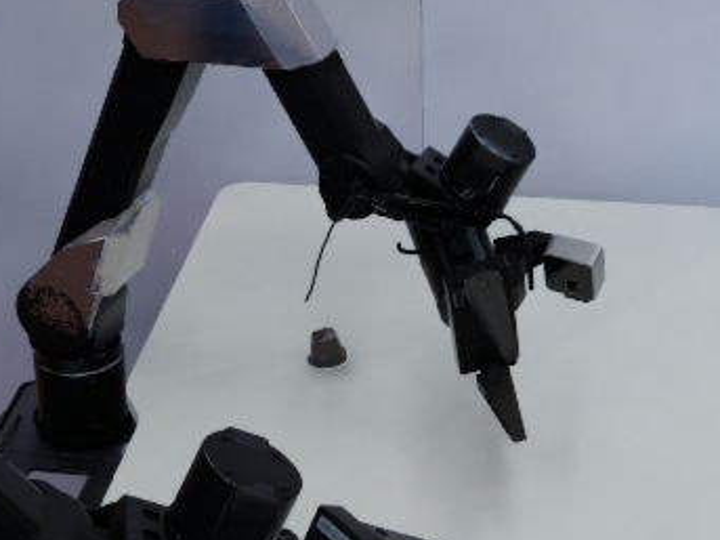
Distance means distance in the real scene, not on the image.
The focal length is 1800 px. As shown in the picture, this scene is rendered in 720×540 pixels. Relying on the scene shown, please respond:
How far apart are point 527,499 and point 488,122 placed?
0.29m

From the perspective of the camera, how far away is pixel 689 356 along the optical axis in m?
1.57

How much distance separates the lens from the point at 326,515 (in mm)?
1023

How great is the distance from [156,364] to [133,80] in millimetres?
273

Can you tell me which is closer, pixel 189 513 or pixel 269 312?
pixel 189 513

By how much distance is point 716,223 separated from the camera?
1788mm

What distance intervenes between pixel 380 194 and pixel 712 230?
0.52 m

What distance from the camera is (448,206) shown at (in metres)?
1.37

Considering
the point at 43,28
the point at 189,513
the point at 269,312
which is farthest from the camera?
the point at 43,28

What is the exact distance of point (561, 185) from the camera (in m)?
1.84

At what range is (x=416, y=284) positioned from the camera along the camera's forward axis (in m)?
1.70

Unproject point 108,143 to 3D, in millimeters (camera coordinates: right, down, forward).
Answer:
(-202, -101, 1474)

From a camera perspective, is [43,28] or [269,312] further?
[43,28]

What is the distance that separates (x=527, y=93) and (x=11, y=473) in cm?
97.8

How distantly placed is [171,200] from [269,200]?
0.426 feet

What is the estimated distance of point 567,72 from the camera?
5.847 ft

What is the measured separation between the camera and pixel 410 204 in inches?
56.01

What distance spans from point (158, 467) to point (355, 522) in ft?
1.51

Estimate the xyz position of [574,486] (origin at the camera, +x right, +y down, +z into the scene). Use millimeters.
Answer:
(169, 171, 1412)

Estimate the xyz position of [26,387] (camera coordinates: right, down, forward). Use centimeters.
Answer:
(-31.4, 11.1, 171.8)

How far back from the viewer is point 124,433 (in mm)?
1641

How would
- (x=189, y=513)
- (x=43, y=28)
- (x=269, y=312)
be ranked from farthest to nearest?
(x=43, y=28) → (x=269, y=312) → (x=189, y=513)
